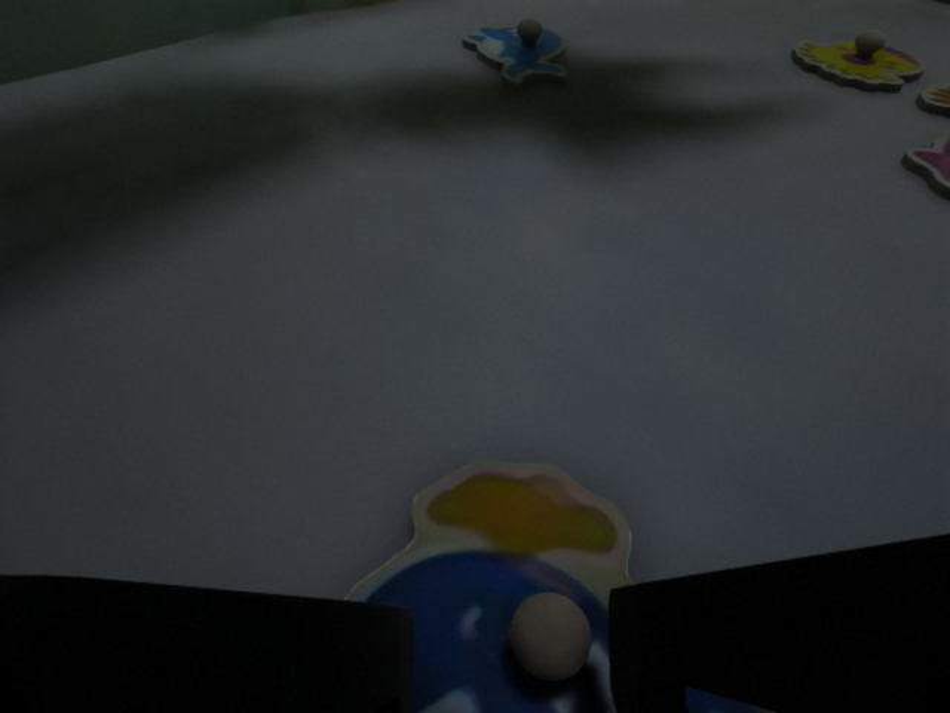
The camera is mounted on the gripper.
How far is point (x=162, y=2) from my fingertips?
a. 32.8 cm b. 120.4 cm c. 62.8 cm
a. 32.8 cm

So is point (x=110, y=505) left of the fingers, or right of them?
a. left b. right
a. left

From the wrist camera view, is point (x=791, y=483) on the gripper's left side?
a. No b. Yes
a. No

Find the distance between point (x=791, y=483) and the camera.
a. 6.2 cm b. 12.2 cm
b. 12.2 cm

